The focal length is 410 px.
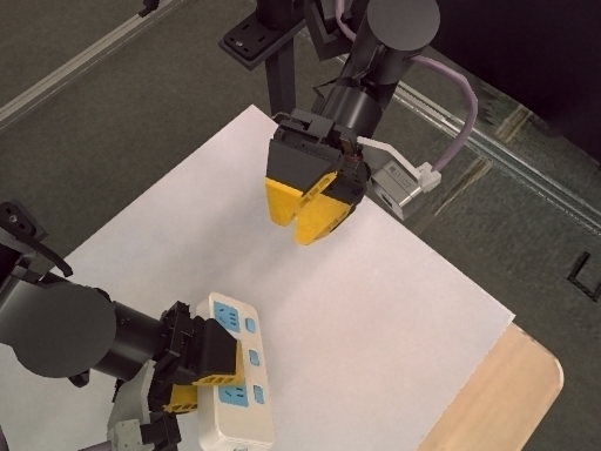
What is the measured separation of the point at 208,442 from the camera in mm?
353

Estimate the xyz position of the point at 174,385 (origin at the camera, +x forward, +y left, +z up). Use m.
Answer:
(0.385, 0.120, -0.152)

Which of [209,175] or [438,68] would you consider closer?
[438,68]

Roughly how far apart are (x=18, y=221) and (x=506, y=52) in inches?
56.11

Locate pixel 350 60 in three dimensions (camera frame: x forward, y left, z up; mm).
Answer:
(388, -48, 158)

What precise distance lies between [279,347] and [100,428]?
236 mm

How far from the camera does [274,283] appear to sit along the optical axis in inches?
21.85

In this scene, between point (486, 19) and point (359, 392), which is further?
point (486, 19)

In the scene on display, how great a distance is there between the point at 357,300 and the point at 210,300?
0.200m

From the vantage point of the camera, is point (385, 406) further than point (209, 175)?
No

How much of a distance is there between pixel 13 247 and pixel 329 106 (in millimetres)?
283

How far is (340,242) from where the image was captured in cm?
57.6

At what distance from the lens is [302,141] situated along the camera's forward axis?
1.111 ft

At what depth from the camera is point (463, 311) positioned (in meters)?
0.539

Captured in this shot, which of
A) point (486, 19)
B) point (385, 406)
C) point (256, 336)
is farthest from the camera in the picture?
point (486, 19)

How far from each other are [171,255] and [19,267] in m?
0.292

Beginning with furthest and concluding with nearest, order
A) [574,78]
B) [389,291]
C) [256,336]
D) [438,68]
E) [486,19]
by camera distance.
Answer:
[486,19] → [574,78] → [389,291] → [256,336] → [438,68]

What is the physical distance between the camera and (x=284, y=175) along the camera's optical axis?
0.330 metres

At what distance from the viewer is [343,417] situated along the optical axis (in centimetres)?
49.4

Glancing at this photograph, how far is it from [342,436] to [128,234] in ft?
1.292

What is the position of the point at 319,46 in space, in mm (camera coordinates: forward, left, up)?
(403, -19, 178)

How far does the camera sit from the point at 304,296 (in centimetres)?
54.8

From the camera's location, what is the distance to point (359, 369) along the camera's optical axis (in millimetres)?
514
